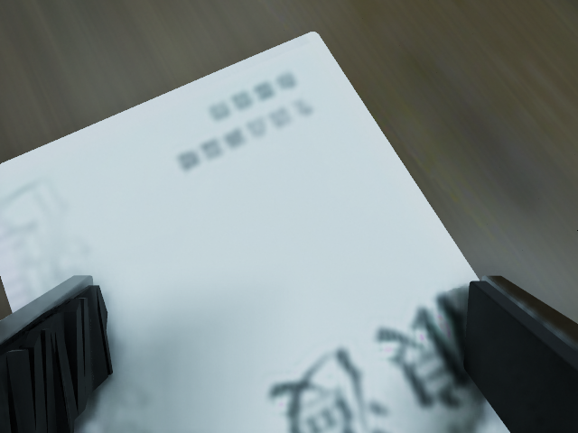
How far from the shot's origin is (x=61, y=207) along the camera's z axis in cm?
11.1

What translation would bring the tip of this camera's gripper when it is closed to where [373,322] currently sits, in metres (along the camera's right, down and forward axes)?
(0.018, 0.001, 0.005)

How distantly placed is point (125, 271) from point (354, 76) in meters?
0.074

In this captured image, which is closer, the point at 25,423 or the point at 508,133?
the point at 25,423

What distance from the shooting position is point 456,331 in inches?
4.02

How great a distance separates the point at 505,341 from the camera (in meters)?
0.080

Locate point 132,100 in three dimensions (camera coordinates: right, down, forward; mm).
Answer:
(-40, -29, 122)

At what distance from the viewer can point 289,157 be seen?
11.5cm

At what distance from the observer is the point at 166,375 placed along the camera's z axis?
0.325 ft

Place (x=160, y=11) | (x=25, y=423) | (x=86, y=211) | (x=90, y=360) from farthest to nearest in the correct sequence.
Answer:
(x=160, y=11) → (x=86, y=211) → (x=90, y=360) → (x=25, y=423)

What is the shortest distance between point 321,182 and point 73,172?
0.058 metres

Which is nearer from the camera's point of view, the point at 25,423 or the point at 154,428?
the point at 25,423

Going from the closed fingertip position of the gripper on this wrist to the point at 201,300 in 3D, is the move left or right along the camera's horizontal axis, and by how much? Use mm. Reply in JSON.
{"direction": "left", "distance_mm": 18}

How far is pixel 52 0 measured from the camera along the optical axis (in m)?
0.132

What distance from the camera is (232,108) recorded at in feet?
0.391

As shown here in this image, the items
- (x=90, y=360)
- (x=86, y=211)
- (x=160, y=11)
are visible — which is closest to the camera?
(x=90, y=360)

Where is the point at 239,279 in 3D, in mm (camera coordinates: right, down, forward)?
(-11, 14, 106)

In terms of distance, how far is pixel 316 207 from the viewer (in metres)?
0.111

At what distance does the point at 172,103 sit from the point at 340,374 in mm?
75

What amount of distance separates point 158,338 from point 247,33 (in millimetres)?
81

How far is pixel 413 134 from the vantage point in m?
0.119

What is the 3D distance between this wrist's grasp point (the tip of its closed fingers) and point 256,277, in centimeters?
1.4

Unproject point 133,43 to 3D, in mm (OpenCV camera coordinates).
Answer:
(-41, -46, 128)

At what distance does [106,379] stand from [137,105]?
0.064 metres

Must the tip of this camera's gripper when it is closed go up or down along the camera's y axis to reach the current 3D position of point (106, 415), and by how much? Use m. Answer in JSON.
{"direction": "down", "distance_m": 0.018}

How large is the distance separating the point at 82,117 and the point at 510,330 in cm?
10.6
